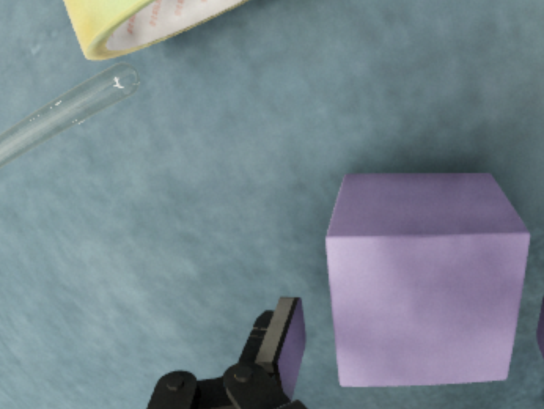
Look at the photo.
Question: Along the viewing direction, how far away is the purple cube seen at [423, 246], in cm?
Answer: 14.4 cm

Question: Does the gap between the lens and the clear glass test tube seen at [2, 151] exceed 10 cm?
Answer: yes

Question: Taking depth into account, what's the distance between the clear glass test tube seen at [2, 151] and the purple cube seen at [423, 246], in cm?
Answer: 23.6 cm

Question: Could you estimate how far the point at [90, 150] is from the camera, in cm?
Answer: 24.5 cm

